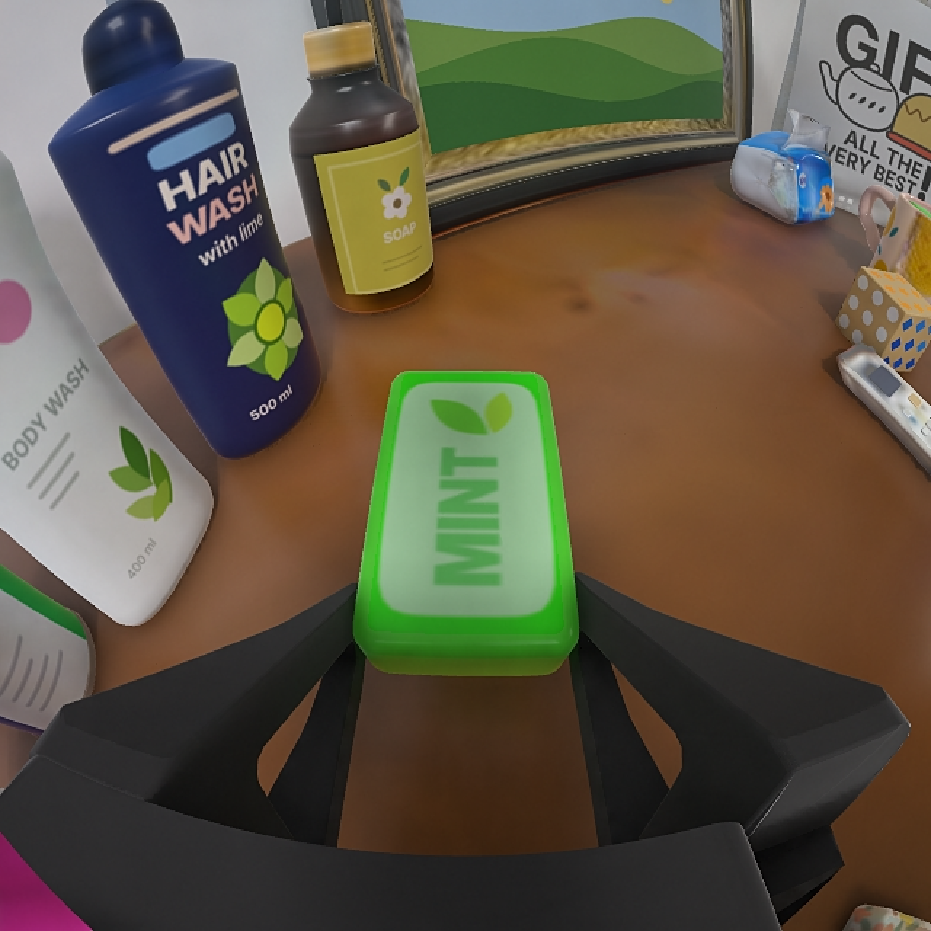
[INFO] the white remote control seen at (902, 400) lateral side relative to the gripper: Right.
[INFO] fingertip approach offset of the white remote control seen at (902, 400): 113 mm.
